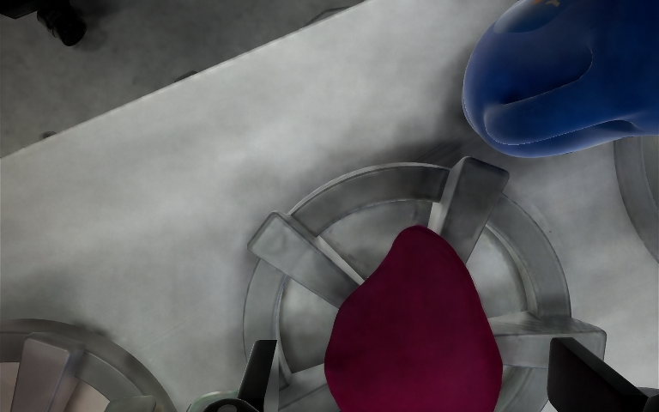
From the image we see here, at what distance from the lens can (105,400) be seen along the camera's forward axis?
19.7 centimetres

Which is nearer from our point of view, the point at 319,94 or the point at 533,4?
the point at 533,4

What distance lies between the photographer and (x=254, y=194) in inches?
7.48

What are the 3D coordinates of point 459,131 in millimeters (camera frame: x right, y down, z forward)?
(51, -29, 187)

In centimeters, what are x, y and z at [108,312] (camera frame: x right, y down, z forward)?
(-9.2, 4.4, 19.7)

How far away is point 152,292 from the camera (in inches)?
7.70

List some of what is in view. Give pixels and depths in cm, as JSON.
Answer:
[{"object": "pink radish plushie", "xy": [377, 333], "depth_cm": 13.9}]

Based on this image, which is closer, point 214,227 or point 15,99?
point 214,227

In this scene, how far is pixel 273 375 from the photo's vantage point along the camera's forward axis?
0.13m

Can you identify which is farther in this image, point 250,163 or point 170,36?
point 170,36

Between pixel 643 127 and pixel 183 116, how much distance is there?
15.1 centimetres

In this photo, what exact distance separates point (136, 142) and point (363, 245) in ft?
0.32

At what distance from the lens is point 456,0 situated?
180 mm

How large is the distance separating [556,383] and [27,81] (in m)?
0.68

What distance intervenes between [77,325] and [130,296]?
0.086 feet

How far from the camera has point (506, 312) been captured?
0.19 meters

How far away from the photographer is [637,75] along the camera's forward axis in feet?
0.30

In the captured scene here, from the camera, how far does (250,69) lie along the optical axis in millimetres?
183
